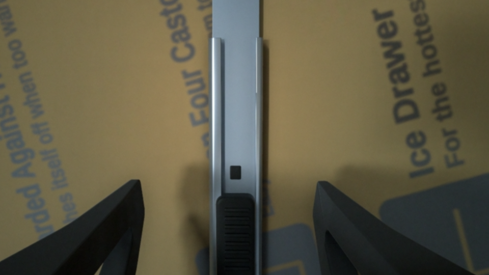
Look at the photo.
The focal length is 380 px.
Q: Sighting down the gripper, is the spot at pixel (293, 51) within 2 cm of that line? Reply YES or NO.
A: NO
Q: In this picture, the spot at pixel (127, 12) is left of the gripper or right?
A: left
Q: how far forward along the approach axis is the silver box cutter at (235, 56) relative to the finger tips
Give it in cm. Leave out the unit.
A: 3.5
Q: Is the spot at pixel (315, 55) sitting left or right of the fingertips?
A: right
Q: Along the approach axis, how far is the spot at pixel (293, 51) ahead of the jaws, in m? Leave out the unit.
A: 0.039
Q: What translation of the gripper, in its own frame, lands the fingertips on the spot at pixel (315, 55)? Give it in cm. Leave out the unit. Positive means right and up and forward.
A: (3.0, 3.2, 3.8)
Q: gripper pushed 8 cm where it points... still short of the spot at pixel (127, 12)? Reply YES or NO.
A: NO
